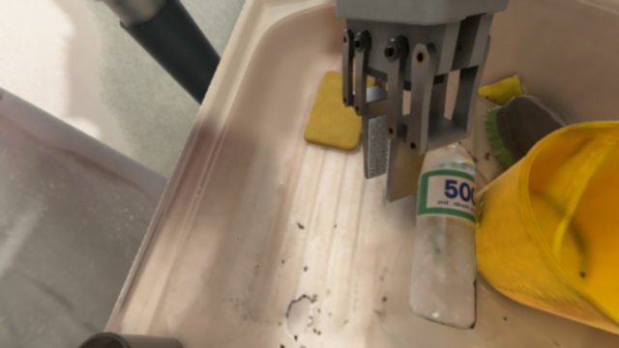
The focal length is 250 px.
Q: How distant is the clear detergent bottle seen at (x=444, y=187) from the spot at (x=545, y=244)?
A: ~9.0 cm.
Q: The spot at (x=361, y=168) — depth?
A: ~30.6 cm.
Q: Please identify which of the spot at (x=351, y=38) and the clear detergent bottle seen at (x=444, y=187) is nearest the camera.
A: The spot at (x=351, y=38).
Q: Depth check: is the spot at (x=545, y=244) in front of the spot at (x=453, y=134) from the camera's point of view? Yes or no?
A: No.
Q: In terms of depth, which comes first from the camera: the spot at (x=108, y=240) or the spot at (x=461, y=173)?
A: The spot at (x=461, y=173).
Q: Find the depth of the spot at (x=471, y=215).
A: ~23.3 cm.
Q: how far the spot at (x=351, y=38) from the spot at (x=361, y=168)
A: ~16.8 cm.
